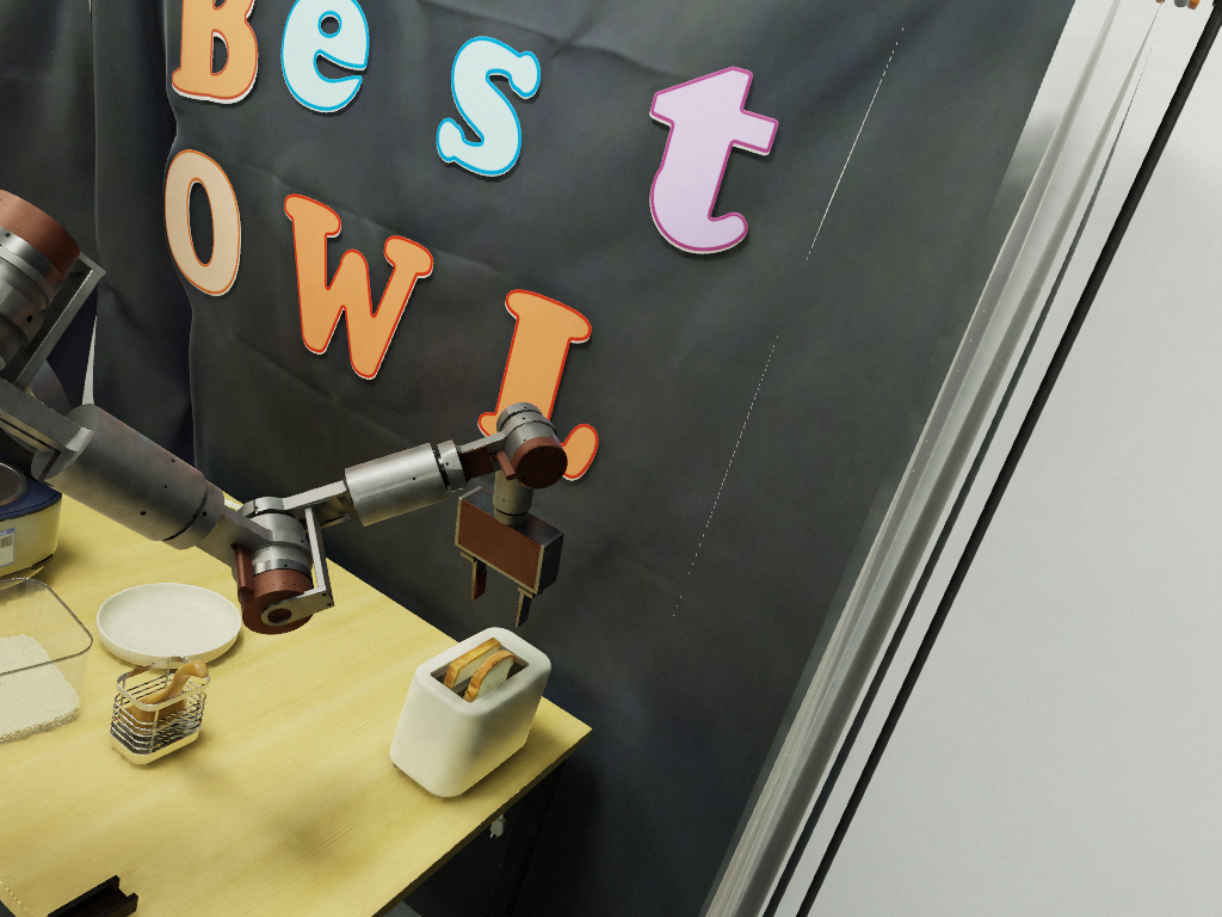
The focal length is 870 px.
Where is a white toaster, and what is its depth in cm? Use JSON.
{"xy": [438, 748], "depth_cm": 122.8}
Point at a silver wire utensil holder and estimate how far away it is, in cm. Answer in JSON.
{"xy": [185, 734], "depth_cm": 120.9}
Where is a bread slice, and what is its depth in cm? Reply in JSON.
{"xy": [495, 671], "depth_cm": 125.3}
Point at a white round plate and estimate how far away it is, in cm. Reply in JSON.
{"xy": [179, 608], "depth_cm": 147.2}
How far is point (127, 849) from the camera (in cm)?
103.4
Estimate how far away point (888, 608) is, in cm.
115.0
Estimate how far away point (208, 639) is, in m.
1.420
